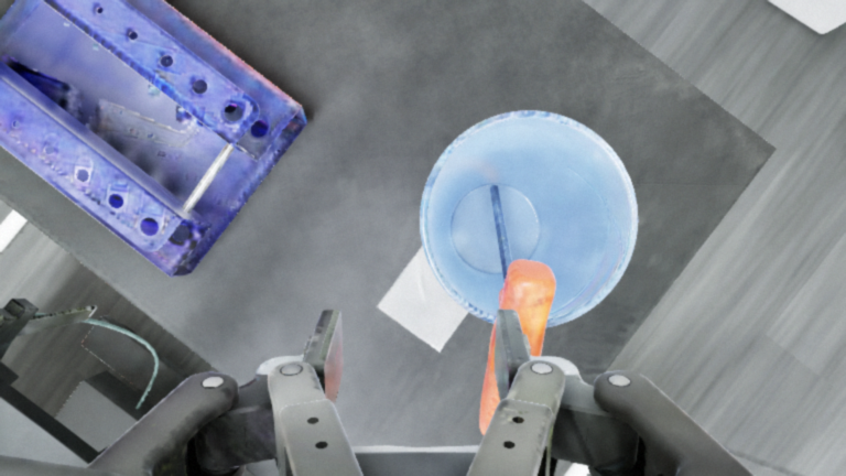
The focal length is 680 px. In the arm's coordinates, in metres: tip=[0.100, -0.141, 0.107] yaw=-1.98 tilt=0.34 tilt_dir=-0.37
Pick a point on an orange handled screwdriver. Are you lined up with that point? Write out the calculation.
Orange handled screwdriver: at (529, 296)
Going straight down, the gripper lands at: (424, 294)
Offset right in the picture ≈ 0.039 m
Offset up in the picture ≈ 0.010 m
Picture right, in the arm's axes = (cos(yaw), sin(yaw)) = (cos(-1.98), sin(-1.98)) = (-0.398, -0.917)
Picture up, in the arm's axes = (-sin(yaw), cos(yaw)) = (0.917, -0.398)
Move = offset right × picture right + offset up × picture up = 0.039 × (-0.398, -0.917) + 0.010 × (0.917, -0.398) = (-0.006, -0.040) m
Target = tip + move = (0.100, -0.141) + (-0.006, -0.040) = (0.094, -0.181) m
Distance to move = √((-0.006)² + (-0.040)²) = 0.040 m
Lined up (within 0.02 m)? 0.040 ≥ 0.02, so no
